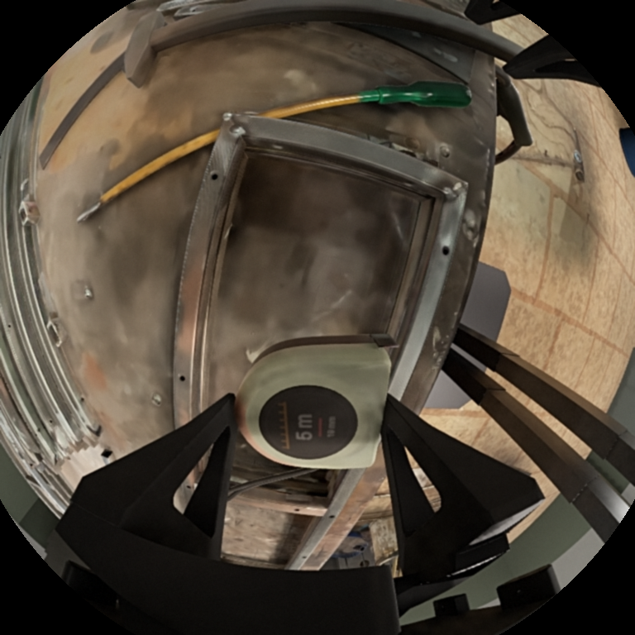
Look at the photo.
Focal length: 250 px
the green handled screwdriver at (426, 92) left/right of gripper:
right
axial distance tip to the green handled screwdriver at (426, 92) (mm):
98
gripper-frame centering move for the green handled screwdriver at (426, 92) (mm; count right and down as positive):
86, -179
